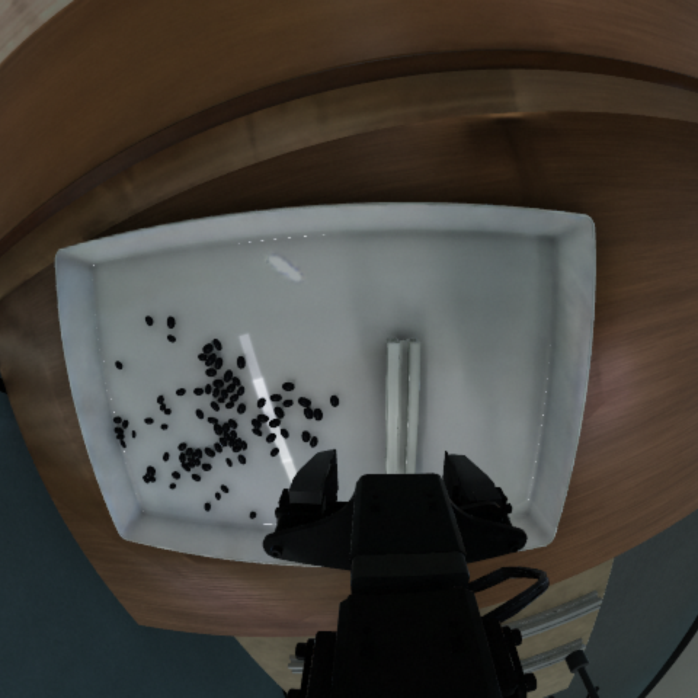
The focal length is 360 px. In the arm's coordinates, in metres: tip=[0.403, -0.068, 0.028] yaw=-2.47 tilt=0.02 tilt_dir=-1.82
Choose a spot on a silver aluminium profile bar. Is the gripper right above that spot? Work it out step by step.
Silver aluminium profile bar: at (404, 399)
Going straight down, the gripper lands at: (384, 418)
Error right in the image ≈ 0.012 m
Error up in the image ≈ 0.021 m
Image right, in the arm's axes = (cos(yaw), sin(yaw)) = (cos(-2.47), sin(-2.47)) = (-0.783, -0.622)
Image up, in the arm's axes = (-sin(yaw), cos(yaw)) = (0.622, -0.783)
Move = error right * image right + error up * image up = 0.012 * (-0.783, -0.622) + 0.021 * (0.622, -0.783) = (0.004, -0.024) m
Goal = tip + move = (0.403, -0.068) + (0.004, -0.024) = (0.407, -0.092) m
Length of the move = sqrt(0.004^2 + (-0.024)^2) = 0.024 m
Lined up (within 0.02 m)? 0.024 >= 0.02, so no
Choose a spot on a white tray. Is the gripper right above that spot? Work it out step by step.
White tray: at (482, 272)
Going straight down, the gripper lands at: (384, 418)
Error right in the image ≈ 0.064 m
Error up in the image ≈ 0.102 m
Image right, in the arm's axes = (cos(yaw), sin(yaw)) = (cos(-2.47), sin(-2.47)) = (-0.783, -0.622)
Image up, in the arm's axes = (-sin(yaw), cos(yaw)) = (0.622, -0.783)
Move = error right * image right + error up * image up = 0.064 * (-0.783, -0.622) + 0.102 * (0.622, -0.783) = (0.013, -0.120) m
Goal = tip + move = (0.403, -0.068) + (0.013, -0.120) = (0.416, -0.188) m
Length of the move = sqrt(0.013^2 + (-0.120)^2) = 0.121 m
Lined up (within 0.02 m)? 0.121 >= 0.02, so no
